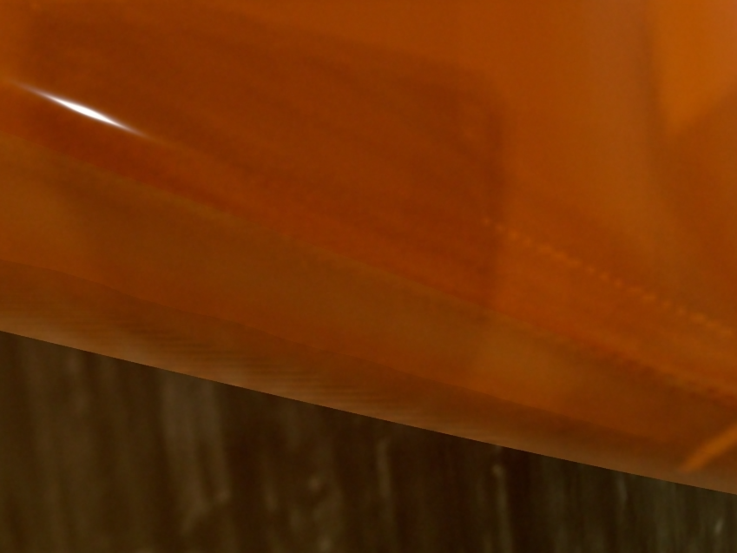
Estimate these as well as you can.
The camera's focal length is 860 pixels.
What distance is the spot at pixel (483,438) from the camera at? Round it. 9 cm
What distance is the spot at pixel (728,312) from the camera at? Round it. 8 cm
What distance is the spot at pixel (637,166) from the camera at? Round it. 7 cm
What distance is the orange box at (351,390) from the camera at? Round it. 7 cm
What distance is the spot at pixel (549,387) from the camera at? Round it. 8 cm
